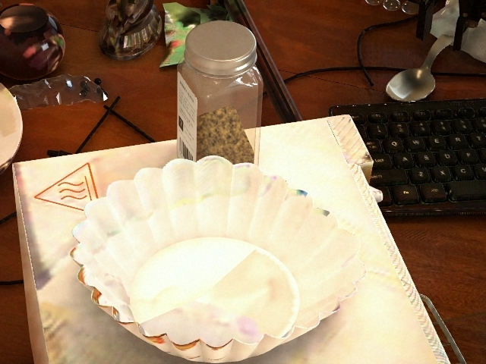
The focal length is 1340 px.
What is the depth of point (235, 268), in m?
0.80
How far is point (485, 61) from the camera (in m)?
1.28
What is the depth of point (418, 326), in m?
0.77
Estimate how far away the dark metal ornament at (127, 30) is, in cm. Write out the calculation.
True span ≈ 6.1 cm
Edges: (99, 30), (161, 30)
Apparent span = 161 − 99 = 62 px
Depth = focal length × true span / apparent span = 1340 × 6.1 / 62 = 131.8 cm
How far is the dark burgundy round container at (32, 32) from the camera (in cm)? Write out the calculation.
True span ≈ 7.1 cm
Edges: (32, 3), (32, 79)
Apparent span = 79 − 3 = 76 px
Depth = focal length × true span / apparent span = 1340 × 7.1 / 76 = 125.2 cm
